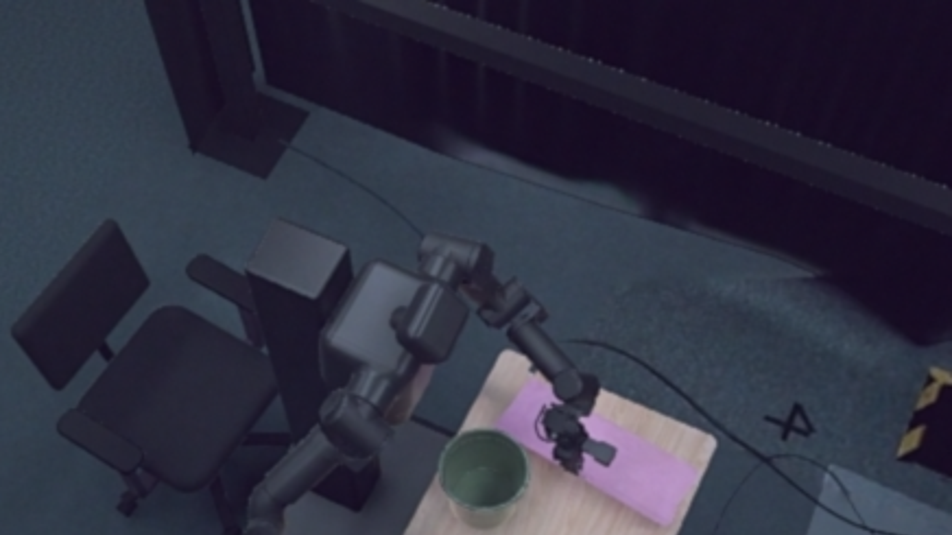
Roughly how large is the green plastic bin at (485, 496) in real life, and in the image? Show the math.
Physical size ≈ 25.6 cm
Opposite edges: (484, 428), (484, 530)
Size in pixels = 530 − 428 = 102 px
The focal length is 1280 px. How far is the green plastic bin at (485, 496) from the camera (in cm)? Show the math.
Distance from the camera = focal length × physical size ÷ size in pixels = 1280 × 25.6 ÷ 102 = 321.3 cm
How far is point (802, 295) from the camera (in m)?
4.128
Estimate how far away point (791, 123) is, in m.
3.603
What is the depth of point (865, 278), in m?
4.008
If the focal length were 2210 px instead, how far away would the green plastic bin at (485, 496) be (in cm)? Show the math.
Distance from the camera = focal length × physical size ÷ size in pixels = 2210 × 25.6 ÷ 102 = 554.7 cm
